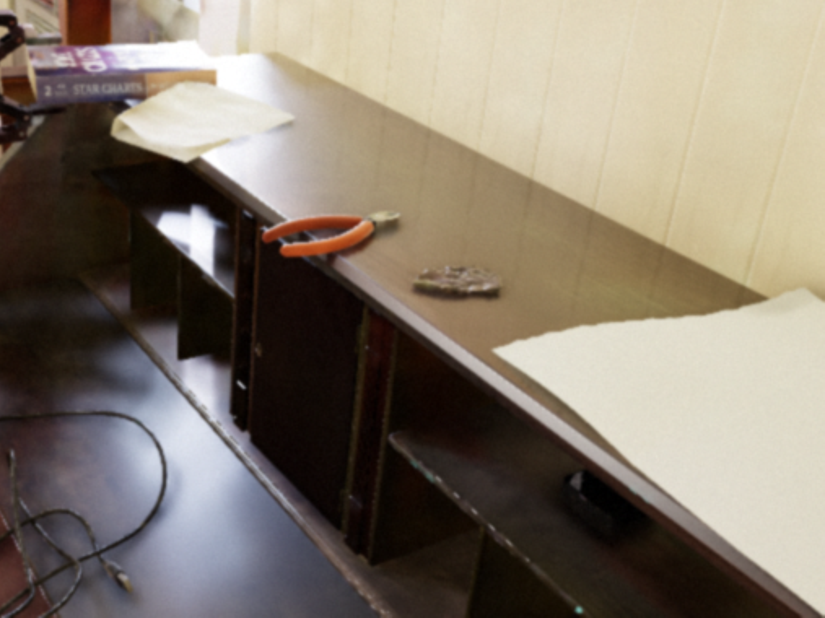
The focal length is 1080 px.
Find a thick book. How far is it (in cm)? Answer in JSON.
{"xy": [122, 67], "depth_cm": 113.8}
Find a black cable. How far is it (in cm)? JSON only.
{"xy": [117, 574], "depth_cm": 83.9}
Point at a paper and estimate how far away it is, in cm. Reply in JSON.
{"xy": [192, 122], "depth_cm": 107.2}
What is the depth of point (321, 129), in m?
1.097
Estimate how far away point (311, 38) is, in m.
1.339
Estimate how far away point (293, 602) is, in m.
0.847
